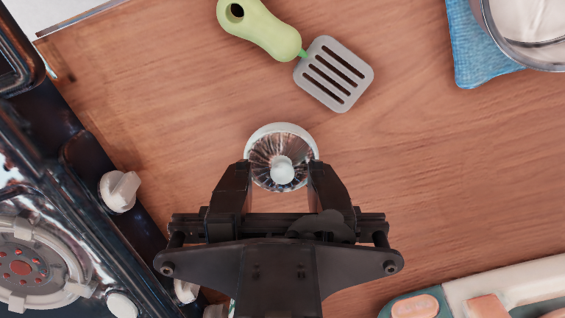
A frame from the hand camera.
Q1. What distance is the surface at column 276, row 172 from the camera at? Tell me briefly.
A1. About 19.2 cm from the camera.

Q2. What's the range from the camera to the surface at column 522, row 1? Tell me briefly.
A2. Somewhere near 17.6 cm.

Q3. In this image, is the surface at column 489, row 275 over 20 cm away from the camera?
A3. Yes.

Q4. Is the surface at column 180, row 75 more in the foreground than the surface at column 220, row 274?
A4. No.

